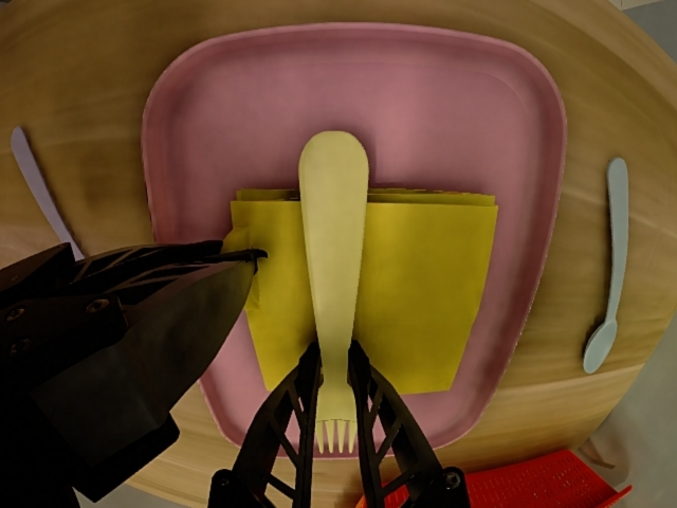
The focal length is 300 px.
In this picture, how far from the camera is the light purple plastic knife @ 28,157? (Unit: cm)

roughly 9.9cm

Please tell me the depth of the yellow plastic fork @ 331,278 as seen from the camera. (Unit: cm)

roughly 10.2cm

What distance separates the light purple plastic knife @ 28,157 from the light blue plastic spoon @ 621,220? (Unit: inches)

roughly 13.8in

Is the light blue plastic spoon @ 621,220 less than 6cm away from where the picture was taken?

no

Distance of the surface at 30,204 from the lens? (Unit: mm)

roughly 113mm

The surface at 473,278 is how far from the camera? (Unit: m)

roughly 0.104m

